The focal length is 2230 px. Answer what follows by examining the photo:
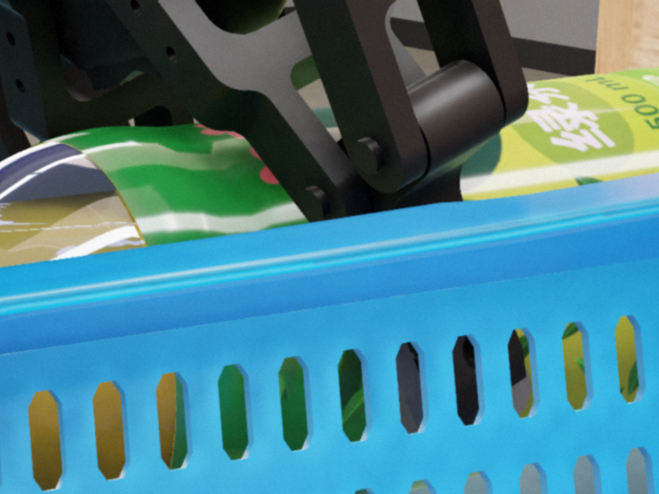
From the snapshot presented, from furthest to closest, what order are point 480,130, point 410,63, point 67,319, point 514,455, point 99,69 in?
point 99,69 → point 410,63 → point 480,130 → point 514,455 → point 67,319

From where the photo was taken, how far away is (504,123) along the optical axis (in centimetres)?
31.1

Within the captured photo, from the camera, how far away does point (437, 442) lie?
0.862 feet

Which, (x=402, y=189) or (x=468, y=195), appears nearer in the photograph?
(x=402, y=189)

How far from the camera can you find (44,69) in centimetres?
36.0

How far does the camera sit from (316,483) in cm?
25.5

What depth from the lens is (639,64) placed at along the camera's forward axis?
142.4 cm

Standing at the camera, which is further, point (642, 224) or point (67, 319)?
point (642, 224)

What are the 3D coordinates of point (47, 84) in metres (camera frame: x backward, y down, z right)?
(-0.362, -0.026, -0.046)

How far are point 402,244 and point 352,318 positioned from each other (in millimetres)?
12

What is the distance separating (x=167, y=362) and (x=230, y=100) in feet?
0.264

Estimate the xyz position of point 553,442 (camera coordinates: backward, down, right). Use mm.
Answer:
(-270, 24, 27)

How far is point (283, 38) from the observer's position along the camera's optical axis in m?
0.323

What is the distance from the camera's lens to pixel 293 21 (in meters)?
0.325

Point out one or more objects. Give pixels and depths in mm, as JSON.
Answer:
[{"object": "blue basket", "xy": [565, 245], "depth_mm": 272}]

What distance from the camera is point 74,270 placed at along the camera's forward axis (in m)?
0.252

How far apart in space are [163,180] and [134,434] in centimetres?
8.6
